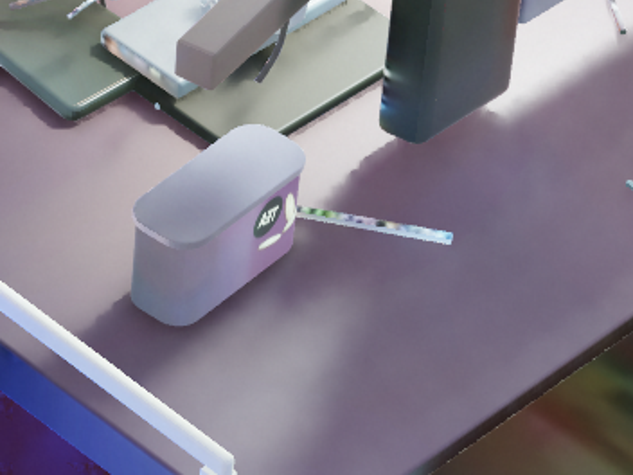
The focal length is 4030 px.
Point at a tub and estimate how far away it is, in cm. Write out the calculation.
Location: (250, 195)
Endpoints: (131, 286), (305, 156)
Size in pixels = sqrt((305 - 131)**2 + (286 - 156)**2) = 217 px
Real size ~ 16.4 cm
Depth = focal length * real size / size in pixels = 4030 * 16.4 / 217 = 304.6 cm
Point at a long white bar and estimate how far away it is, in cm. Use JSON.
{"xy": [205, 447], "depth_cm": 273.4}
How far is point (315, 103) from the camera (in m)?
3.23
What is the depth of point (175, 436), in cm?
275.2
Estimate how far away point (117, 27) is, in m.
3.24
